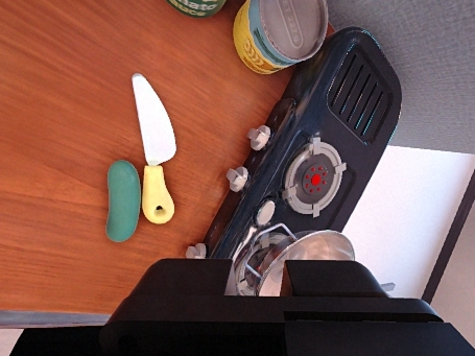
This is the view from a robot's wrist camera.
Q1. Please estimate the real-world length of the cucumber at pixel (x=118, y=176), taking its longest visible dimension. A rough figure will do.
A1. about 7 cm

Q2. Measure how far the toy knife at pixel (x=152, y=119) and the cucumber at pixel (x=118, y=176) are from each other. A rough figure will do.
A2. about 6 cm

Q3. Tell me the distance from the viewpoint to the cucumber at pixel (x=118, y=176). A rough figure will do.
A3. about 16 cm

